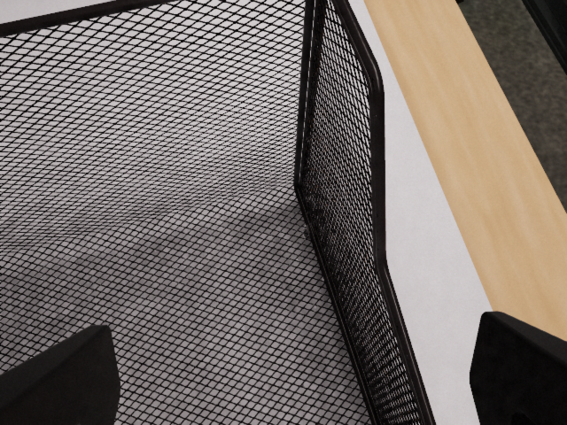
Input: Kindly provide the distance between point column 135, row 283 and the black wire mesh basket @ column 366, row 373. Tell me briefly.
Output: My estimate is 12.6 cm.
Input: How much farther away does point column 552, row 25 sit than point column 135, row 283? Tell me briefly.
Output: Looks like 90.8 cm.
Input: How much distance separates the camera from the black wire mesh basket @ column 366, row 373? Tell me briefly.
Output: Its depth is about 24.4 cm.
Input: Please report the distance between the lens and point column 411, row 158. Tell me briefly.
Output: I'd estimate 31.7 cm.
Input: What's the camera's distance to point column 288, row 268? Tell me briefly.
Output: Maybe 28.6 cm.
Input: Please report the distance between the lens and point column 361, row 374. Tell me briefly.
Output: Close to 24.9 cm.
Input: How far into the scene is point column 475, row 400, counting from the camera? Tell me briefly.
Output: Depth: 8.1 cm.
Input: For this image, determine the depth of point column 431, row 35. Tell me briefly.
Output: Roughly 38.6 cm from the viewpoint.
